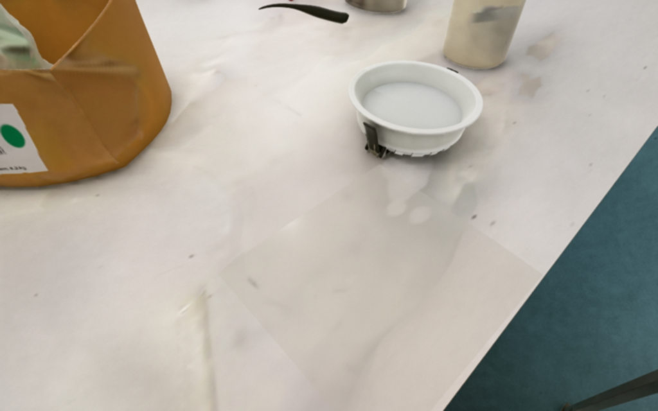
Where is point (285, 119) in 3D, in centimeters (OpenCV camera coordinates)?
(-5.8, -11.5, 57.1)

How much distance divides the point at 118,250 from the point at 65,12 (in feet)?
1.118

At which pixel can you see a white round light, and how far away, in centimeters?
(394, 95), 55.4 centimeters

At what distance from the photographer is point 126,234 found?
42.6 cm

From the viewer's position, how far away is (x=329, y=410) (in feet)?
1.024

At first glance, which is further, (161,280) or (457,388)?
(161,280)

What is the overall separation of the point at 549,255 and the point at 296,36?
1.815ft

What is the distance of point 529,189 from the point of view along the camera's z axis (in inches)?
19.08

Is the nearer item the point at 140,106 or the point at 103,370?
the point at 103,370

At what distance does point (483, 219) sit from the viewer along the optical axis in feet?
1.477

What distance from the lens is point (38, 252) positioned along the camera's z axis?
408 mm

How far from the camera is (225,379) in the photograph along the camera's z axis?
0.327 metres

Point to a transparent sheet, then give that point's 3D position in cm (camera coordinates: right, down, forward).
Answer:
(436, 293), at (9.4, 7.6, 37.1)

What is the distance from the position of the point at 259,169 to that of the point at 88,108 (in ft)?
0.597

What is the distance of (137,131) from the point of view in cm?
50.4

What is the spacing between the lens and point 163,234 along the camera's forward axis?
0.426m

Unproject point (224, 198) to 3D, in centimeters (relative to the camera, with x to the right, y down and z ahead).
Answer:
(-11.4, -0.8, 46.4)

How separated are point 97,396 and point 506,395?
1.153m

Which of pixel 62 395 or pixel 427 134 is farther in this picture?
pixel 427 134
